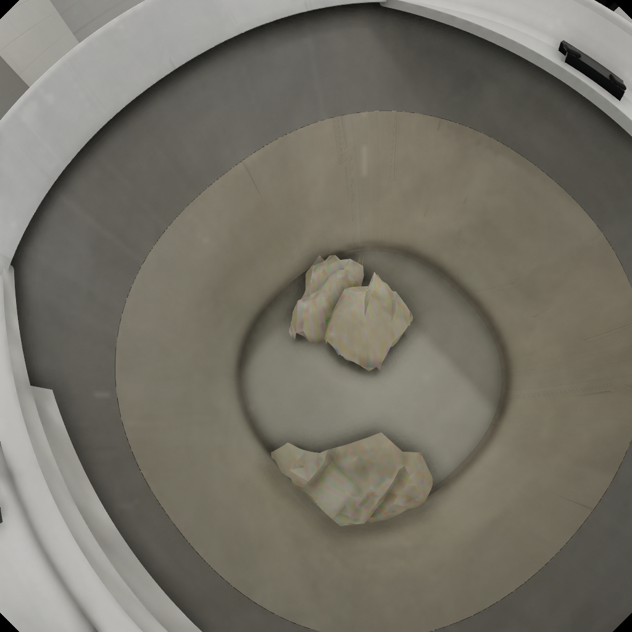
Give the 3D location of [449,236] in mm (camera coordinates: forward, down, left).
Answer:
(120, -35, -59)

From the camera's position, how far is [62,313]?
0.048 m

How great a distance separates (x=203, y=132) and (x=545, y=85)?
0.085m

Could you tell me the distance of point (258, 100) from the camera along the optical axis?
0.206 ft

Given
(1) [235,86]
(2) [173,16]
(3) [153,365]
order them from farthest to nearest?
(3) [153,365] > (1) [235,86] > (2) [173,16]

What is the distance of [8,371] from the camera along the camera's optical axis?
0.022 metres

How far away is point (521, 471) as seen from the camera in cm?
7.6

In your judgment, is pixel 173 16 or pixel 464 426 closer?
pixel 173 16

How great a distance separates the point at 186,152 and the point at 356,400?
11.7 centimetres

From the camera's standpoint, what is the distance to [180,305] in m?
0.093

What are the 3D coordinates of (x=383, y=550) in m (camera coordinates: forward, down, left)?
(0.080, 0.082, -0.024)

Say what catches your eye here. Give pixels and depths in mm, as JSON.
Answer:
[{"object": "crumpled paper", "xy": [361, 497], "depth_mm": 91}]

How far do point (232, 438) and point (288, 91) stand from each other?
0.400ft

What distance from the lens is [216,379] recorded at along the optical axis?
12.1cm

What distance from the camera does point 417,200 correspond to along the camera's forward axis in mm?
112

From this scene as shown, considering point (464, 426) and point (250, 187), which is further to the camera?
point (464, 426)

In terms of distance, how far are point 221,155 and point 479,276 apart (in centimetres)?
11.5

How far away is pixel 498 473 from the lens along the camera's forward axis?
0.286 feet
